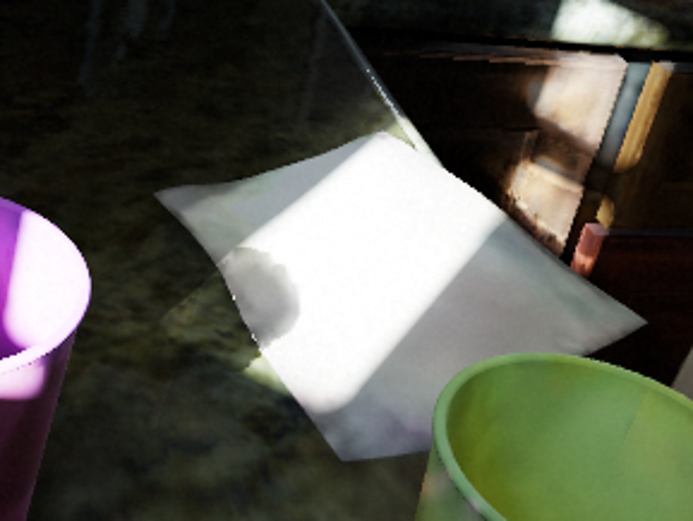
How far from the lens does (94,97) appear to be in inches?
22.98

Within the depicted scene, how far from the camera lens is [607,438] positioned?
1.072 feet

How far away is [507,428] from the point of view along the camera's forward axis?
0.325 metres

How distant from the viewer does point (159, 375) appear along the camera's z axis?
41.9cm

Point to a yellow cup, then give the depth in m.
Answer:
[574,507], 0.336 m

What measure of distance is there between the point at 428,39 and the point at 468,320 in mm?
449

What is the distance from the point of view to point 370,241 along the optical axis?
1.712ft

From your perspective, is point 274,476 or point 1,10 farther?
point 1,10

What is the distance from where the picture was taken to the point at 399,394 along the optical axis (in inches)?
17.19

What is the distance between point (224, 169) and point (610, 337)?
0.177m

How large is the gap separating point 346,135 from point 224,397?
0.219m

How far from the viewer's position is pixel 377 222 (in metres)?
0.537

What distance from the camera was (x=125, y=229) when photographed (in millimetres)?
492

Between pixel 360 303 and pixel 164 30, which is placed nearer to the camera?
pixel 360 303

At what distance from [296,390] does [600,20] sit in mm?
529

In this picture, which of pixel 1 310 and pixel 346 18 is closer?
pixel 1 310

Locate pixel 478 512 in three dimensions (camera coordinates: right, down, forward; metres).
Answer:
(0.027, 0.053, 0.266)

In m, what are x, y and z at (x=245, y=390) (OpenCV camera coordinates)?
(-0.034, 0.043, 0.423)

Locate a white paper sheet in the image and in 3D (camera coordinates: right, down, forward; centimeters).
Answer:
(336, 231), at (-0.4, -1.2, 52.2)
